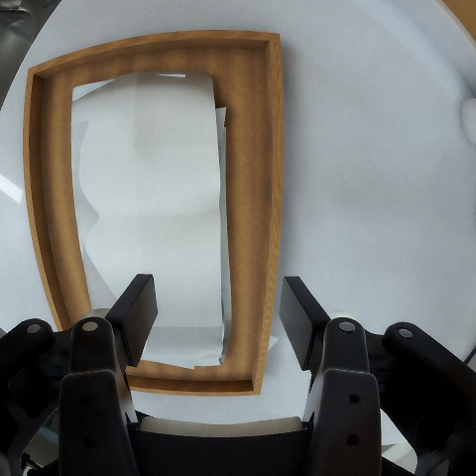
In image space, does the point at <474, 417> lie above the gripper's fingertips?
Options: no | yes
no
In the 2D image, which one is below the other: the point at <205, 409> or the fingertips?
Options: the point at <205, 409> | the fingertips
the point at <205, 409>
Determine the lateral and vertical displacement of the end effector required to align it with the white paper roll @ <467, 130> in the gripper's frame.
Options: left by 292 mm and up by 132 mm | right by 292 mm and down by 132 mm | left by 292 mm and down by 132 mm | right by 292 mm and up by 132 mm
right by 292 mm and up by 132 mm
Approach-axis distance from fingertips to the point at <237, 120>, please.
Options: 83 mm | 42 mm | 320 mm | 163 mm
83 mm
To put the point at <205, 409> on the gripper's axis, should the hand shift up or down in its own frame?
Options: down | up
down
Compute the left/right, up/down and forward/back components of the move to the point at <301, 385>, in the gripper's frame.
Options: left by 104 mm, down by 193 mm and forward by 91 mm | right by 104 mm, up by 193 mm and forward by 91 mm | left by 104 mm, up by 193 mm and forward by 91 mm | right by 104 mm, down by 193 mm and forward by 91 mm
right by 104 mm, down by 193 mm and forward by 91 mm
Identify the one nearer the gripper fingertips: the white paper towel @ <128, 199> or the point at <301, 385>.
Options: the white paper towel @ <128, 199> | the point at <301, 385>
the white paper towel @ <128, 199>
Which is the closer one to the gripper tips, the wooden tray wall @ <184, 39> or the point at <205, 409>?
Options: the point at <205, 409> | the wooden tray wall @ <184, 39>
the wooden tray wall @ <184, 39>
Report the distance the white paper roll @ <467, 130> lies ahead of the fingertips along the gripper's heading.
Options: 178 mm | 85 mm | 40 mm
85 mm
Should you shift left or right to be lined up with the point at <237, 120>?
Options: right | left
right
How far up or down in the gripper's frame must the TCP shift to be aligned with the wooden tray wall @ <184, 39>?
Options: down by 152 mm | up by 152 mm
up by 152 mm
